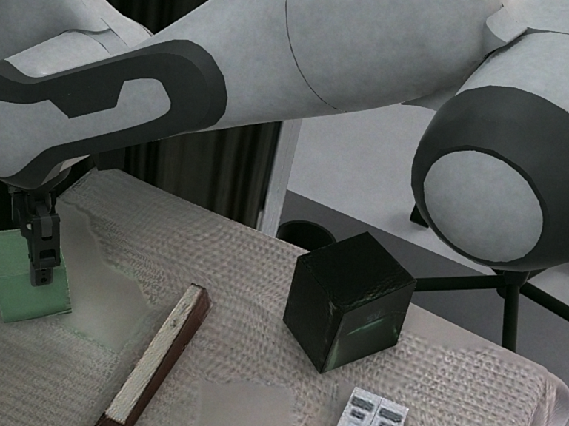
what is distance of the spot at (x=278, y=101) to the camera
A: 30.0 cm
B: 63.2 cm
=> B: 63.2 cm
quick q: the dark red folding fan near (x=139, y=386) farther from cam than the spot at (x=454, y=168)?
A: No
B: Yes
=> B: Yes
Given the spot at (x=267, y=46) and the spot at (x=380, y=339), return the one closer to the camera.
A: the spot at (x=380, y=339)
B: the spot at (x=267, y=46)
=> B: the spot at (x=267, y=46)
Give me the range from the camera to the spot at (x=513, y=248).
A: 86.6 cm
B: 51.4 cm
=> B: 51.4 cm
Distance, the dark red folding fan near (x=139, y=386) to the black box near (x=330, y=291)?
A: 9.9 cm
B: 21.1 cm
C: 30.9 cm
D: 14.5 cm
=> B: 21.1 cm
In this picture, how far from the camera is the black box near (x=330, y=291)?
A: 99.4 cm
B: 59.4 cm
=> A: 99.4 cm
